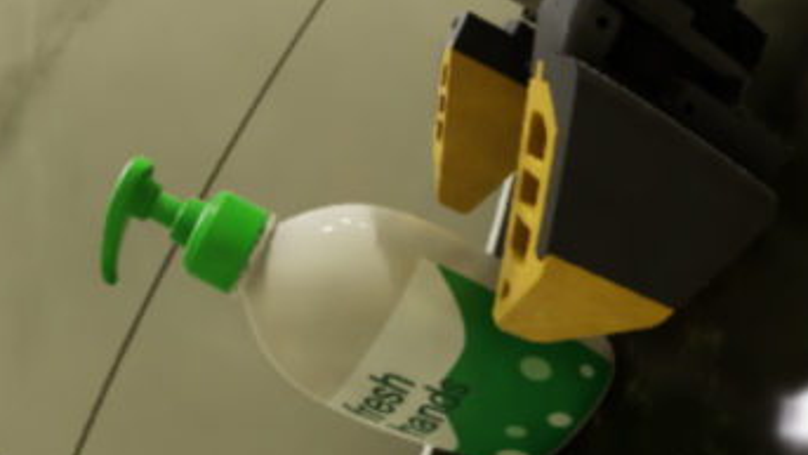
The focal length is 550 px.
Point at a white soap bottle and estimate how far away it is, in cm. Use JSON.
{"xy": [330, 326], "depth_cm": 15.5}
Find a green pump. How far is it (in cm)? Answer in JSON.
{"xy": [215, 225], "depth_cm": 15.3}
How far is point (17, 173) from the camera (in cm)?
23.2
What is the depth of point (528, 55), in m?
0.207
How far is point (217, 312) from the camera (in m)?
0.254
